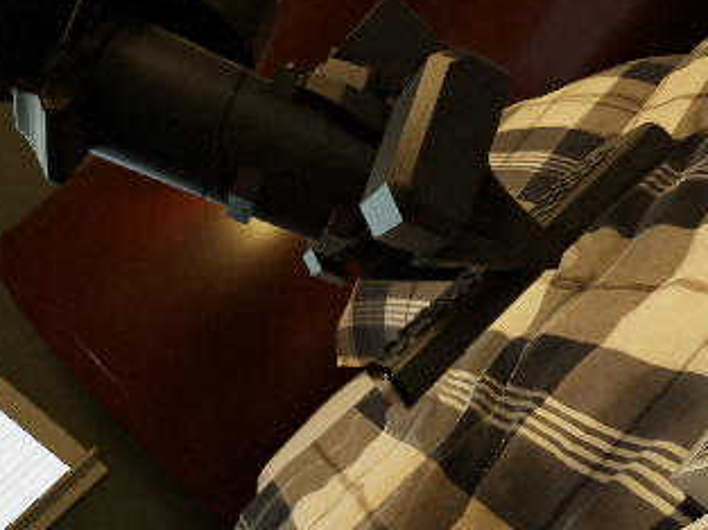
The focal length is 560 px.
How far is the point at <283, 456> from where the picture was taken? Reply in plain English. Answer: It's roughly 37.7 in from the lens.
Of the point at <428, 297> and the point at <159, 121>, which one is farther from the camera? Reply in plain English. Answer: Farther: the point at <428, 297>
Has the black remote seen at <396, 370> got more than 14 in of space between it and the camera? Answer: no
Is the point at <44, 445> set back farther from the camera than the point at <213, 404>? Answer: yes
